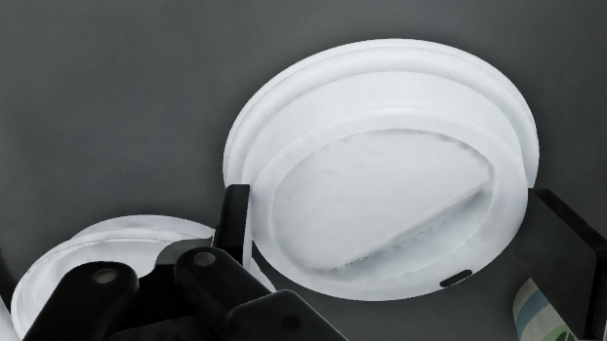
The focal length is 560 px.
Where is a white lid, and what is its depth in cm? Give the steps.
Location: (387, 201)
Edges: (222, 170), (537, 170)
Apparent span = 537 − 222 = 315 px
Physical span ≈ 8.9 cm
Depth = focal length × physical span / apparent span = 560 × 8.9 / 315 = 15.8 cm
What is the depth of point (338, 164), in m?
0.146
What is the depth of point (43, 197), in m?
0.179
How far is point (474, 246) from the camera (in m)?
0.160
